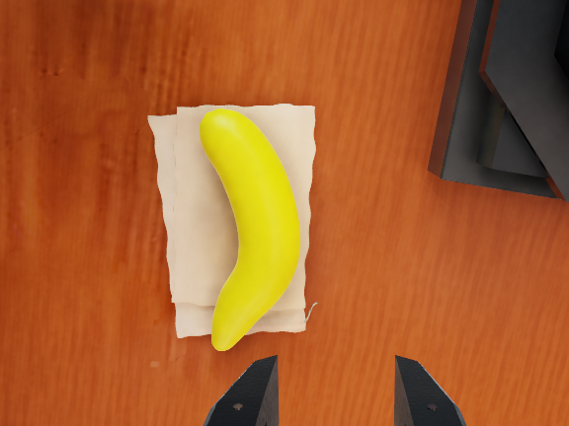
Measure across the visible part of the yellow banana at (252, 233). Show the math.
Actual size ≈ 9.7 cm
Edges: (246, 117), (257, 320)
Size in the image = √((257 − 246)² + (320 − 117)²) = 203 px
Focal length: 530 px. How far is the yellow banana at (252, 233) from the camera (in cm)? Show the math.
Distance from the camera = focal length × actual size ÷ size in the image = 530 × 9.7 ÷ 203 = 25.3 cm
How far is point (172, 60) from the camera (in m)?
0.257
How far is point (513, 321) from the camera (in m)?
0.289
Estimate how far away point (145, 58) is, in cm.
25.6
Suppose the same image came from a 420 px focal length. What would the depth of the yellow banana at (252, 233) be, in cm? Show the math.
Distance from the camera = focal length × actual size ÷ size in the image = 420 × 9.7 ÷ 203 = 20.1 cm
